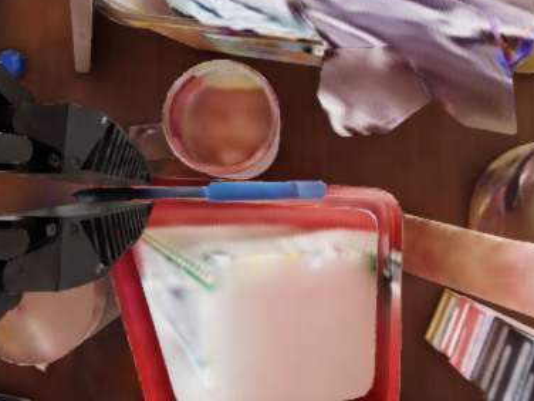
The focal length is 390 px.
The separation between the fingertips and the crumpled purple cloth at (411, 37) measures 0.171 m.
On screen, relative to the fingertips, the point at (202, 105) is higher.
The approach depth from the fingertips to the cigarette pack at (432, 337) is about 0.161 m.
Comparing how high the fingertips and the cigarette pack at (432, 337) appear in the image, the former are higher.
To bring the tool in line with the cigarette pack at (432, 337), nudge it right.
